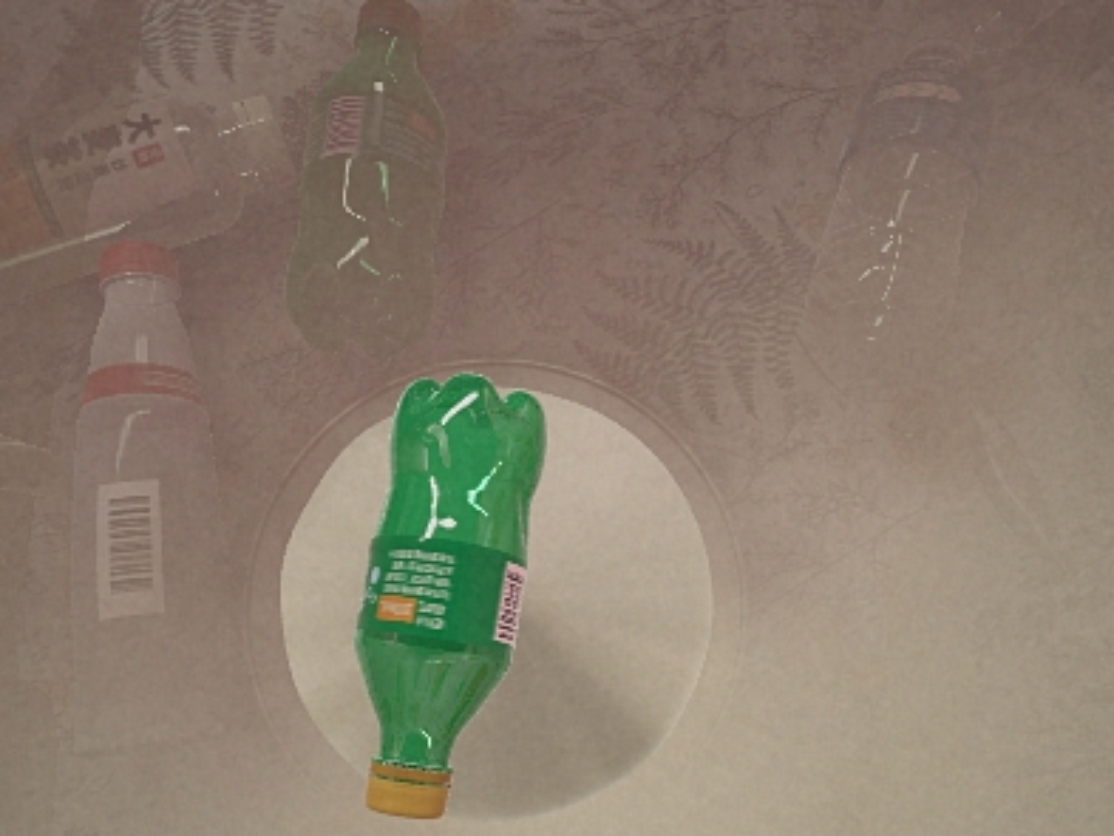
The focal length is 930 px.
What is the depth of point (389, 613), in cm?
32.9
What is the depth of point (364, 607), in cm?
34.1
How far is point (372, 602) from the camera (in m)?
0.34
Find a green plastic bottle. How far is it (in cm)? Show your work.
Pixel: (457, 548)
Opposite edges: (412, 767), (480, 374)
Apparent size = √((480 - 412)² + (767 - 374)²) = 399 px
Real size ≈ 14.4 cm
Distance = focal length · real size / apparent size = 930 · 14.4 / 399 = 33.6 cm
